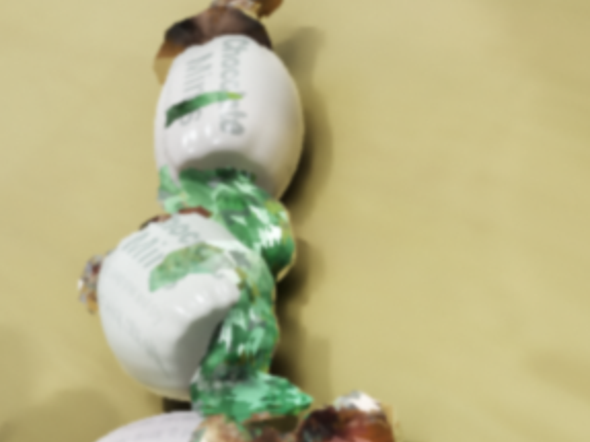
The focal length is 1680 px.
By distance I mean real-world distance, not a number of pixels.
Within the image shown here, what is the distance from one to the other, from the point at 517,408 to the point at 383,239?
3.8 centimetres

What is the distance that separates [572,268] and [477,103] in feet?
0.118

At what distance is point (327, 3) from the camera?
9.77 inches

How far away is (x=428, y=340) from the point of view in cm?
18.7

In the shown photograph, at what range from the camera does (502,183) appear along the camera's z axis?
197 millimetres

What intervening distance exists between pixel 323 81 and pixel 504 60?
1.25 inches

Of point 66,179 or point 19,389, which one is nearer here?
point 19,389

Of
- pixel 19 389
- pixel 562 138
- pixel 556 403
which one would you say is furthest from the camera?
pixel 19 389

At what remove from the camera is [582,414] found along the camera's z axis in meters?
0.167

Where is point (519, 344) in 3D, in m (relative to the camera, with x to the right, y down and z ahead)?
(0.024, 0.013, 0.179)

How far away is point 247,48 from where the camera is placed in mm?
222

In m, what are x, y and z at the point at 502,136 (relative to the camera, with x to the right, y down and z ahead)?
(0.025, -0.010, 0.203)

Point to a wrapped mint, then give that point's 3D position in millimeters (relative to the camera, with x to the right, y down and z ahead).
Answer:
(241,138), at (-7, -10, 212)

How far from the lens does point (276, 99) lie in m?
0.218

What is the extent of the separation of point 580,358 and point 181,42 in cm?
8.2

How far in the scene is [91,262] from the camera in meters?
0.221

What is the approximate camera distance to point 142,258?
20.0 cm

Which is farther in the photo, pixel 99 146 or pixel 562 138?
pixel 99 146
